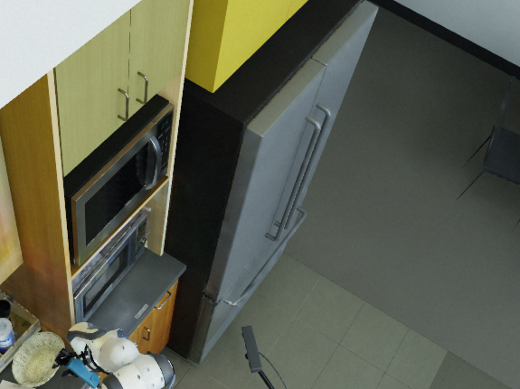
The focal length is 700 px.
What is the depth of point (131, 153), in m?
2.18
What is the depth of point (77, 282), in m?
2.57
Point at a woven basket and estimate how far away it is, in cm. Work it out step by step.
Pixel: (27, 377)
Endpoints: (21, 384), (55, 333)
Size in the image = √((55 − 21)² + (384 − 333)²) = 61 px
Real size ≈ 23.5 cm
Depth = focal length × real size ÷ size in the image = 700 × 23.5 ÷ 61 = 269.7 cm
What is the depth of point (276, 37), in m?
2.50
